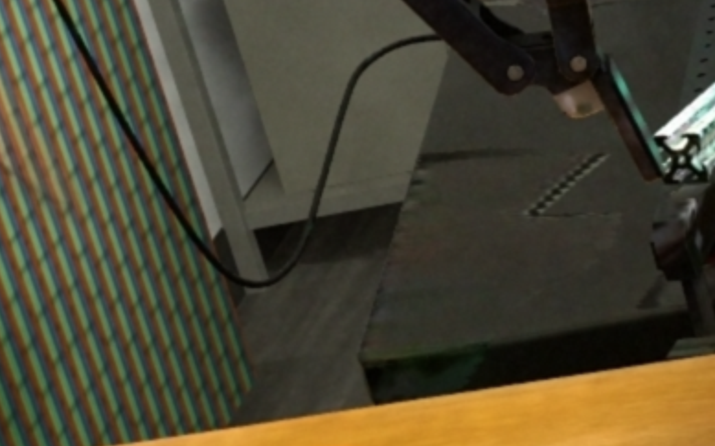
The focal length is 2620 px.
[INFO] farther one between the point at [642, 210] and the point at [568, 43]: the point at [642, 210]
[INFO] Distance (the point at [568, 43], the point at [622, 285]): 0.44 m
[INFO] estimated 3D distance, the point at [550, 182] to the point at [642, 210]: 0.09 m
